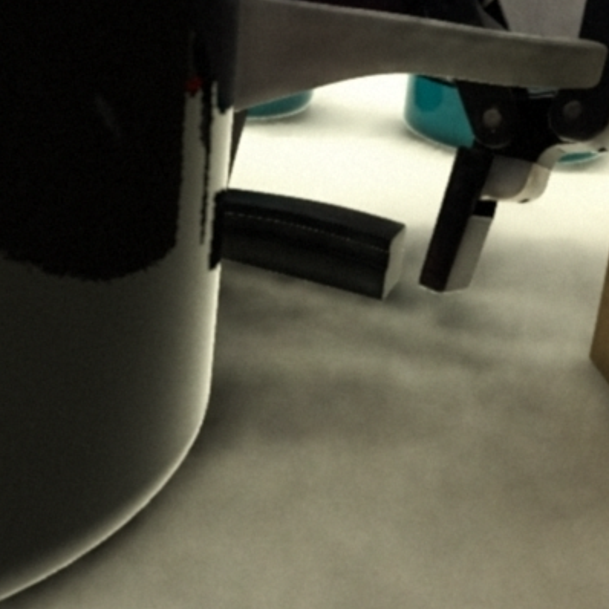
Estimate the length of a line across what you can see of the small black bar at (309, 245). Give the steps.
Real span ≈ 2.3 cm
Opposite edges: (301, 279), (321, 202)
Apparent span = sqrt((321 - 301)^2 + (279 - 202)^2) = 80 px
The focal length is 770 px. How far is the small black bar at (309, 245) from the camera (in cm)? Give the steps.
Depth = focal length * real span / apparent span = 770 * 2.3 / 80 = 22.1 cm
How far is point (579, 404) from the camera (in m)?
0.169
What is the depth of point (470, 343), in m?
0.190
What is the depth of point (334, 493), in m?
0.132
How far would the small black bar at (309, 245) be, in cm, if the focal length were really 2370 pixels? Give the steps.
Depth = focal length * real span / apparent span = 2370 * 2.3 / 80 = 68.1 cm
